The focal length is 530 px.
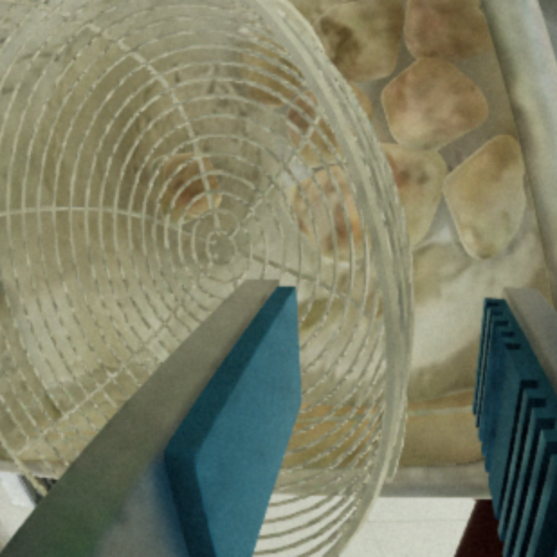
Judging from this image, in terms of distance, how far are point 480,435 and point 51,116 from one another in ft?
1.386

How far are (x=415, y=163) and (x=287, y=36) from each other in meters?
0.175

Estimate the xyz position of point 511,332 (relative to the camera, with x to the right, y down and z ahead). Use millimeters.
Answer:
(30, 6, 63)

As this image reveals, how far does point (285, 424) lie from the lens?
0.249 feet

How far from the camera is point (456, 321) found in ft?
0.783

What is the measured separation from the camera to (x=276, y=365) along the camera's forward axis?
7.1cm

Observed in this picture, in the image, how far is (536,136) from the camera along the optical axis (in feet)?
0.439

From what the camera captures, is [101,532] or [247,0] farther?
[247,0]

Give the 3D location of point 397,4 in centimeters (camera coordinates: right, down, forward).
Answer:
(4.9, -13.3, 22.8)

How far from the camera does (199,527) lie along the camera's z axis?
0.043 m

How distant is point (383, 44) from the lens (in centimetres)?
22.8

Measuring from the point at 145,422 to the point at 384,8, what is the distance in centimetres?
23.4

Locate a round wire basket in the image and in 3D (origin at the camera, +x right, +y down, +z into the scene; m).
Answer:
(401, 282), at (0.019, 0.000, 0.079)

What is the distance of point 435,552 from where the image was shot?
4.489ft

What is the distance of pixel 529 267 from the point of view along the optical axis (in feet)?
0.748
